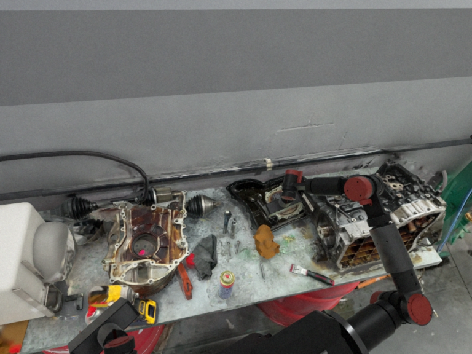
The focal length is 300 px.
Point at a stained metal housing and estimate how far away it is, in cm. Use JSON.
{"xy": [169, 236], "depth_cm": 119.2}
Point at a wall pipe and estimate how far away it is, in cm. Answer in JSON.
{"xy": [297, 161], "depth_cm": 147.2}
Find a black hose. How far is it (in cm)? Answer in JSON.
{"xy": [101, 154], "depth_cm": 118.9}
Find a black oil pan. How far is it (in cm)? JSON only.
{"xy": [240, 187], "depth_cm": 152.1}
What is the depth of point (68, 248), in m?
1.15
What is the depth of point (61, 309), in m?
1.10
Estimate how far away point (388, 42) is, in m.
1.11
